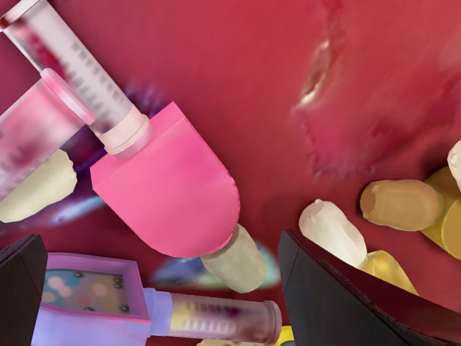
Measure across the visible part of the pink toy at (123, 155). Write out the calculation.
Real size ≈ 4.9 cm
Opposite edges: (91, 181), (181, 111)
Size in the image = √((181 − 91)² + (181 − 111)²) = 114 px
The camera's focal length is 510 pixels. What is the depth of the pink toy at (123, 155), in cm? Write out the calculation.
Depth = focal length × real size / size in the image = 510 × 4.9 / 114 = 21.9 cm
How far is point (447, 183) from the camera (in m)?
0.27
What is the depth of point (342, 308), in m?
0.10
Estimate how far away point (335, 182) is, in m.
0.27
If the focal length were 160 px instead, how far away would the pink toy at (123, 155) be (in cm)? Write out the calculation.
Depth = focal length × real size / size in the image = 160 × 4.9 / 114 = 6.9 cm
